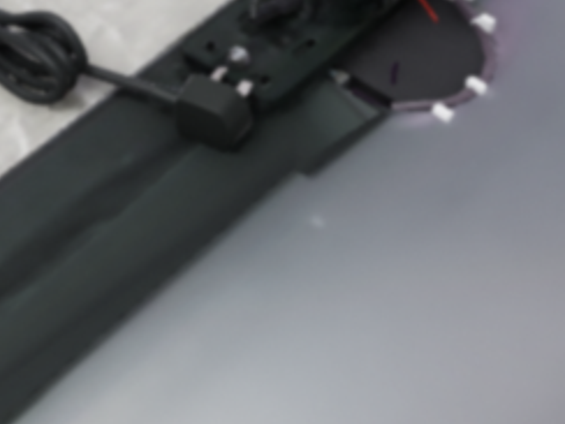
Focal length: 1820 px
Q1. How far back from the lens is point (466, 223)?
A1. 0.964 meters

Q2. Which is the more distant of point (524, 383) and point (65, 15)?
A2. point (65, 15)

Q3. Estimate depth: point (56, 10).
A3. 1.064 meters

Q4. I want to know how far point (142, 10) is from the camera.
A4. 1.068 meters

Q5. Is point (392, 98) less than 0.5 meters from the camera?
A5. no

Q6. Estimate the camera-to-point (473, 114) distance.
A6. 1.019 meters

